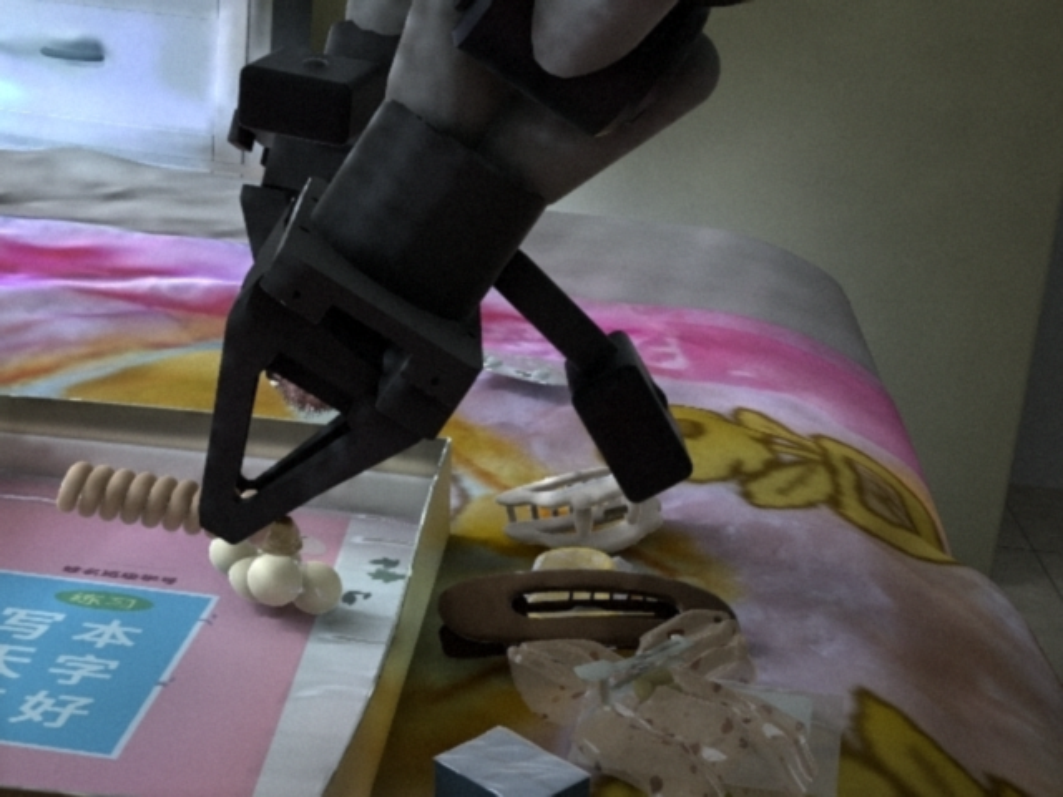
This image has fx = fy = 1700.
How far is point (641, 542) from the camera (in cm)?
74.2
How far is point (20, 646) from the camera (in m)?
0.598
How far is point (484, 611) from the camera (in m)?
0.606
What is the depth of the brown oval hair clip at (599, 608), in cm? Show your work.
True size: about 10.8 cm
Opposite edges: (442, 618), (722, 601)
Apparent size = sqrt((722 - 442)^2 + (618 - 601)^2) = 281 px
Depth = focal length * true size / apparent size = 1700 * 10.8 / 281 = 65.3 cm
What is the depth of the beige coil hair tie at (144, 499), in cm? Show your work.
True size: about 4.2 cm
Opposite edges: (61, 486), (197, 508)
Apparent size = sqrt((197 - 61)^2 + (508 - 486)^2) = 138 px
Depth = focal length * true size / apparent size = 1700 * 4.2 / 138 = 51.7 cm
